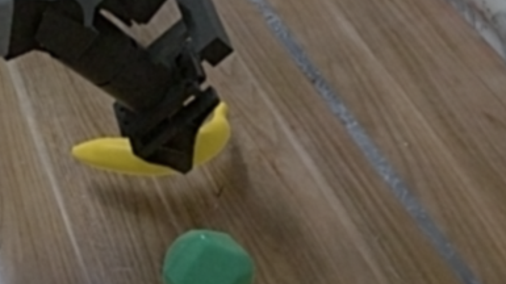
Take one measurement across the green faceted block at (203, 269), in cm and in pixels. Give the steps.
Actual size ≈ 8.5 cm
Edge pixels: (162, 269), (253, 269)
Apparent size = 253 - 162 = 91 px
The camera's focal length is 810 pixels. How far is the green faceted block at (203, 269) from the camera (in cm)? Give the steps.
Depth = focal length · actual size / apparent size = 810 · 8.5 / 91 = 75.7 cm
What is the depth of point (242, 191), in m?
0.91
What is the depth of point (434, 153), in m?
0.98
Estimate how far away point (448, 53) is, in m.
1.11
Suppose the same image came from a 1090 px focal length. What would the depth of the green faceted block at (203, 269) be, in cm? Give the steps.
Depth = focal length · actual size / apparent size = 1090 · 8.5 / 91 = 101.8 cm
